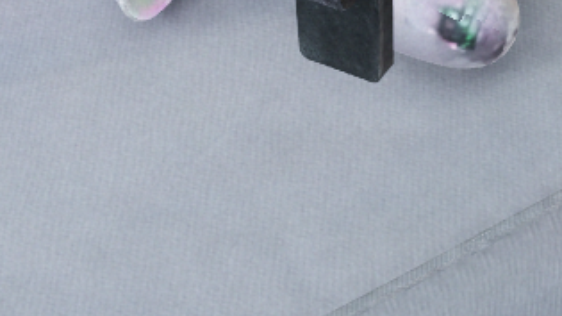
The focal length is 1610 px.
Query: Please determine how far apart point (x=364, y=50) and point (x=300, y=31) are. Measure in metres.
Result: 0.017 meters.
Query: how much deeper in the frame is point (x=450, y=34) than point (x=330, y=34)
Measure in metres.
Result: 0.164 meters.
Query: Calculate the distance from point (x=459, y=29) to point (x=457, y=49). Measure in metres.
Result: 0.007 meters.
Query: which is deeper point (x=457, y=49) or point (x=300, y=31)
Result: Point (x=457, y=49).
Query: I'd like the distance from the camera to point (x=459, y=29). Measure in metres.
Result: 0.525 meters.
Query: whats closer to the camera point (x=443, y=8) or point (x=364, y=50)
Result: Point (x=364, y=50).
